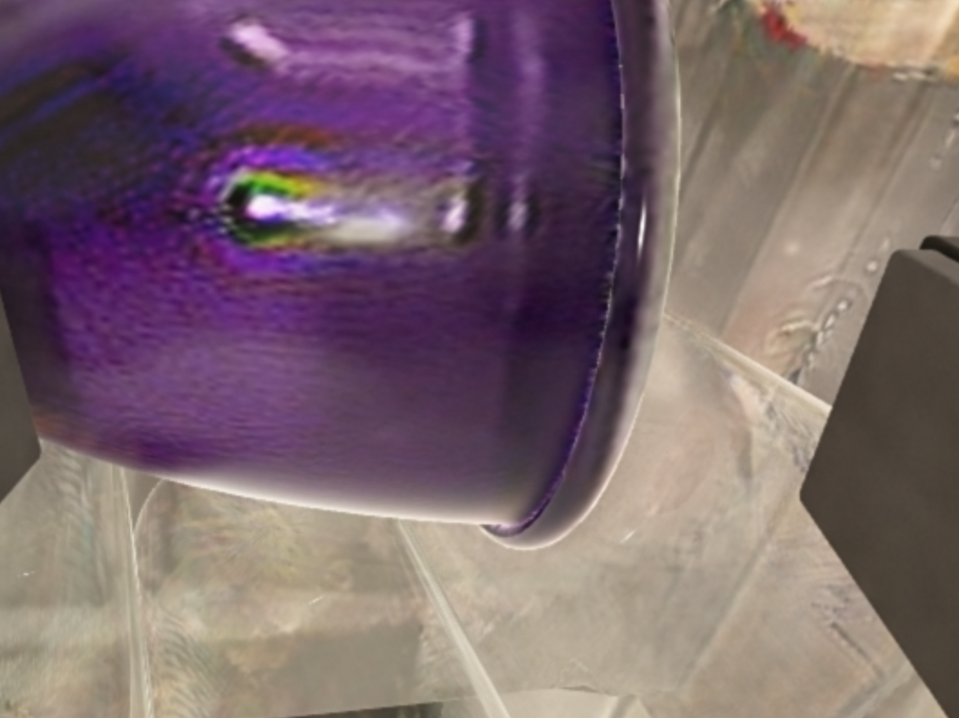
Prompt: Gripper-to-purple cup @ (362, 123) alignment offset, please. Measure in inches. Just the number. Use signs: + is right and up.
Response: (-0.3, 0.7)

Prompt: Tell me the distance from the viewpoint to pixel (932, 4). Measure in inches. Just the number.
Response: 6.5

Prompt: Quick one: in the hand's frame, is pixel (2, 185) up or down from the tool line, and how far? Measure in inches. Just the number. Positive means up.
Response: 0.5

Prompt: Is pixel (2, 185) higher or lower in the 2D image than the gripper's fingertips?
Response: higher

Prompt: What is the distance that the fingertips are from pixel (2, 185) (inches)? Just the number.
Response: 1.9

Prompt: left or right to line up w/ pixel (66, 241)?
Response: left

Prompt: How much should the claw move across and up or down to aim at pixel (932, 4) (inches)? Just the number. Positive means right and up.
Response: (4.4, 1.1)

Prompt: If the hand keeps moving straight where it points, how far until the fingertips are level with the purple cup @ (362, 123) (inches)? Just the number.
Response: 0.6

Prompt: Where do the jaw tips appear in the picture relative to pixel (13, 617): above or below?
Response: above

